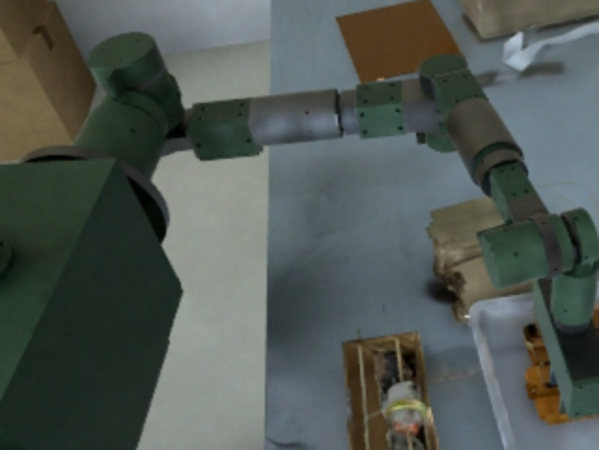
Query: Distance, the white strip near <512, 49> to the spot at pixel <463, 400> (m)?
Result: 0.85 m
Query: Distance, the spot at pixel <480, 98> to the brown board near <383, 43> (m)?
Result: 0.84 m
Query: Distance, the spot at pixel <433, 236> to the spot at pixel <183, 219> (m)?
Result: 1.51 m
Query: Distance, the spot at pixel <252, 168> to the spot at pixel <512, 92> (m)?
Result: 1.30 m
